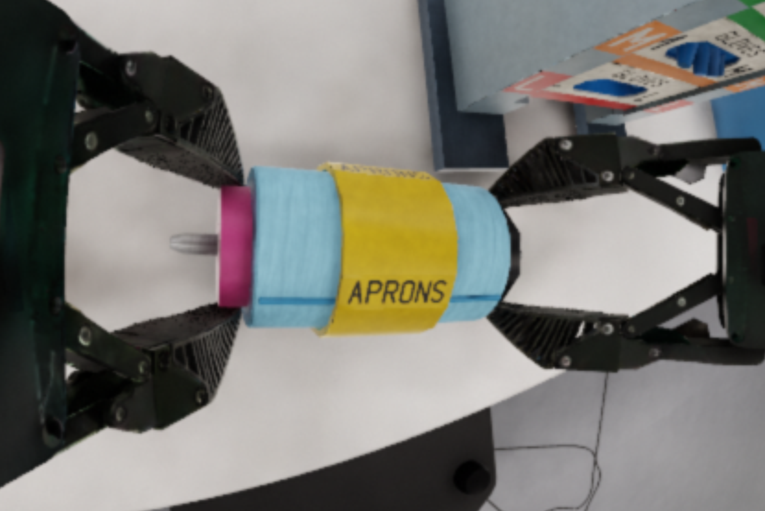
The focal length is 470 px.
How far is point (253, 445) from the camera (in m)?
0.22
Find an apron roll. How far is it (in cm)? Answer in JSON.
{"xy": [308, 211], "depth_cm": 17.0}
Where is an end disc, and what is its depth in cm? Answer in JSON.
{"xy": [236, 225], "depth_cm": 16.4}
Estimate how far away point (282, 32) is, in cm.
24.6
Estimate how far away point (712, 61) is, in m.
0.19
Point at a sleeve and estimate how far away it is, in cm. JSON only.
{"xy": [404, 224], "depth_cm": 18.0}
